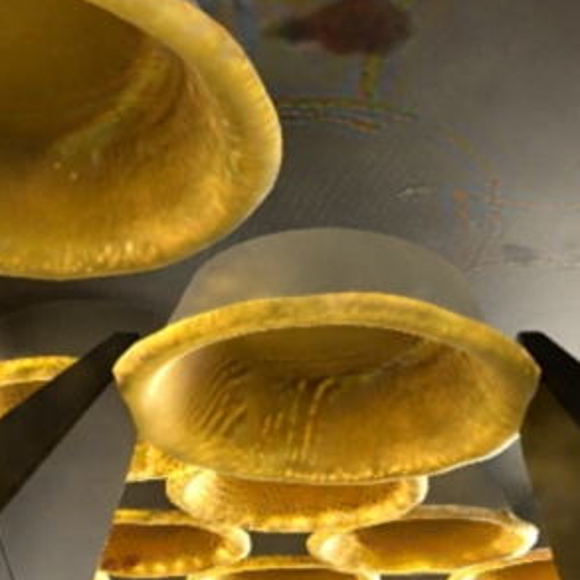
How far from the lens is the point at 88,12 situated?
12.0 cm

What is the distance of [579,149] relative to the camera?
150mm

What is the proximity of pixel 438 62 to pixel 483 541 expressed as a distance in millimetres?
197

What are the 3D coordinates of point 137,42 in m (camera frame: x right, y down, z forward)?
(-0.020, -0.032, 0.124)

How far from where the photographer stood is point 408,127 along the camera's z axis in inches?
5.72

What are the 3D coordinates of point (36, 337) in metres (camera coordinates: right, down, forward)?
(-0.047, 0.009, 0.184)

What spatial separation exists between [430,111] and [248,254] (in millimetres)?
35

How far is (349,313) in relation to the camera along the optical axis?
0.122 m

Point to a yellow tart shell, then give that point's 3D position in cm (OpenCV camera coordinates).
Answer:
(286,317), at (0.0, 0.3, 12.2)

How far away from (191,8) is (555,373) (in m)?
0.073

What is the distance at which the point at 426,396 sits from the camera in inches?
6.53

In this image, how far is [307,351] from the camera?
0.166 metres

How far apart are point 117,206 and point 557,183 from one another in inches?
2.82

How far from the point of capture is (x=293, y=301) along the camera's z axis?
122 mm

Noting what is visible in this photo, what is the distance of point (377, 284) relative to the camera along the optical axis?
130 millimetres
